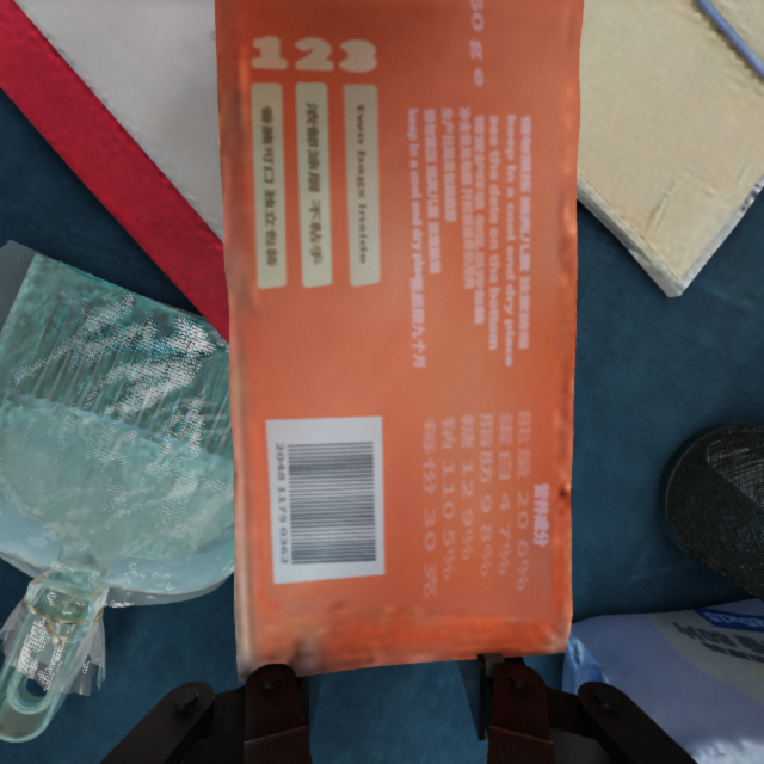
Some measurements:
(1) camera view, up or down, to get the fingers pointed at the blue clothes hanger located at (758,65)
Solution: up
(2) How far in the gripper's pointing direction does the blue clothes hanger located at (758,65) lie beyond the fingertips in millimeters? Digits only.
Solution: 84
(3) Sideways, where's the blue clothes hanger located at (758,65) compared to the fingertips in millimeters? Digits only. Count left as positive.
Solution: -183
